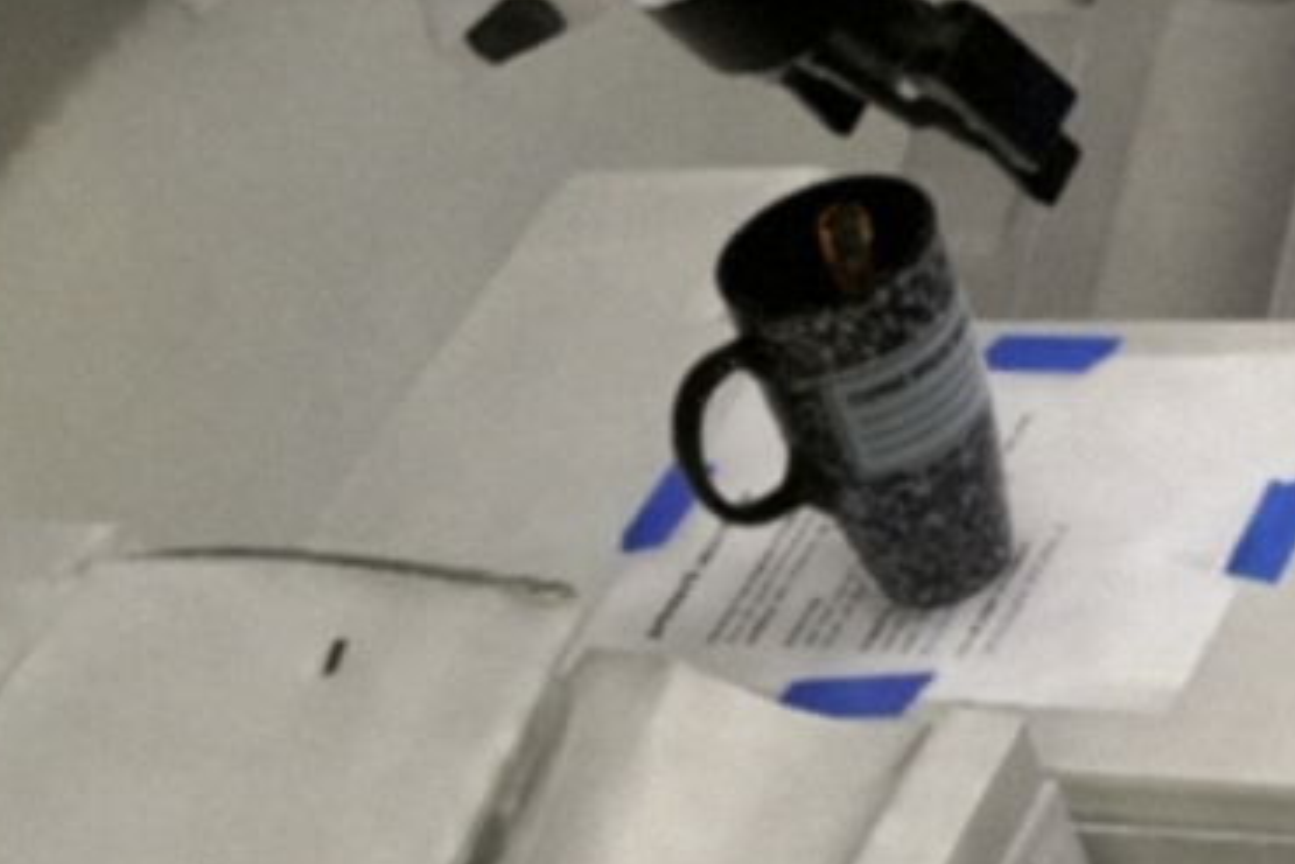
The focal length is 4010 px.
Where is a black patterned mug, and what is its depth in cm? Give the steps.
Location: (936, 540)
Endpoints: (787, 194), (864, 580)
Size in pixels = √((864 − 787)² + (580 − 194)²) = 394 px
Actual size ≈ 15.4 cm
Depth = focal length × actual size / size in pixels = 4010 × 15.4 / 394 = 156.7 cm
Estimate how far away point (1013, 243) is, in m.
1.854
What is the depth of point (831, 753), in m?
1.484
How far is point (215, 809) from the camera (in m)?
1.425
